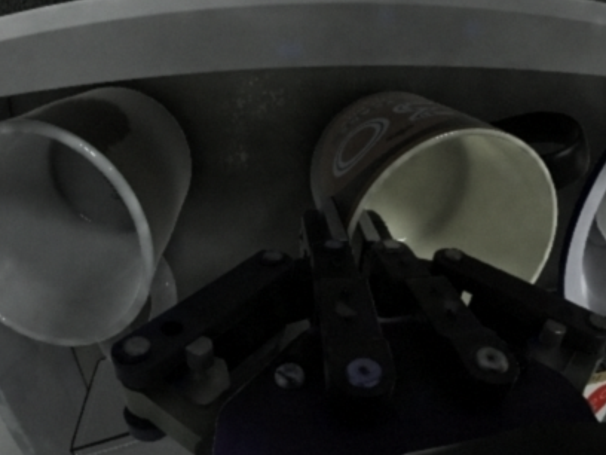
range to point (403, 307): 105 millimetres
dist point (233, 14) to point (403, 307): 77 millimetres
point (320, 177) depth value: 198 millimetres
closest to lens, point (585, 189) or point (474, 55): Point (474, 55)
